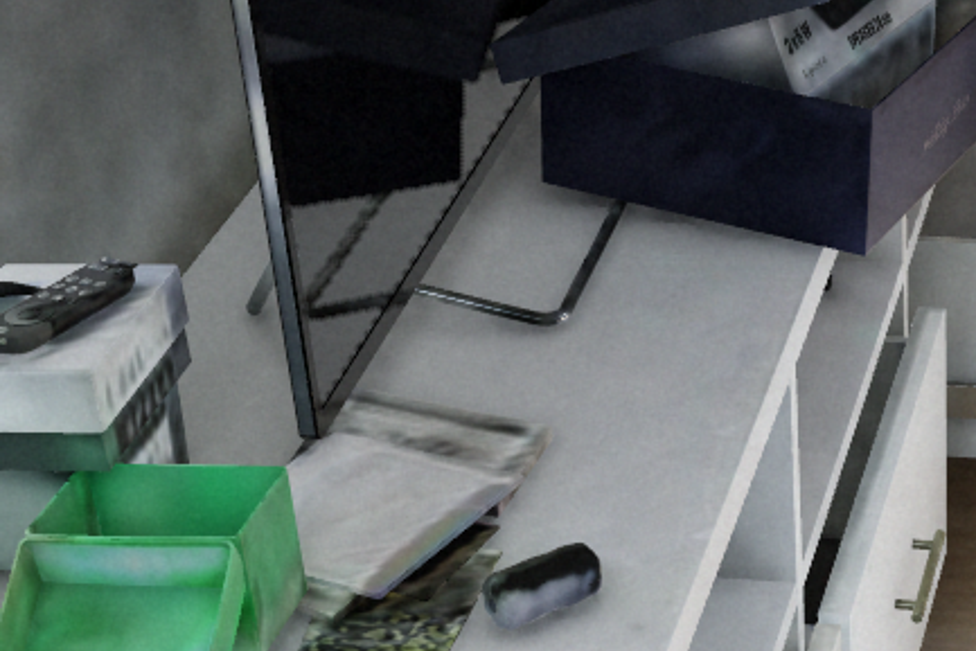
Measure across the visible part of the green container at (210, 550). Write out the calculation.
True span: about 16.9 cm
Opposite edges: (9, 576), (305, 576)
Span in the image = 305 - 9 = 296 px
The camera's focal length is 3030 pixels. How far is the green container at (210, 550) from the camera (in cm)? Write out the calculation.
Distance from the camera = focal length * true span / span in the image = 3030 * 16.9 / 296 = 173.0 cm
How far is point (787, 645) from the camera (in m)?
2.23
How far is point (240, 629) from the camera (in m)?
1.73
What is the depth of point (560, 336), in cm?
210.0
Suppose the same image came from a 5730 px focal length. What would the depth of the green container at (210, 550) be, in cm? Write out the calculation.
Distance from the camera = focal length * true span / span in the image = 5730 * 16.9 / 296 = 327.2 cm
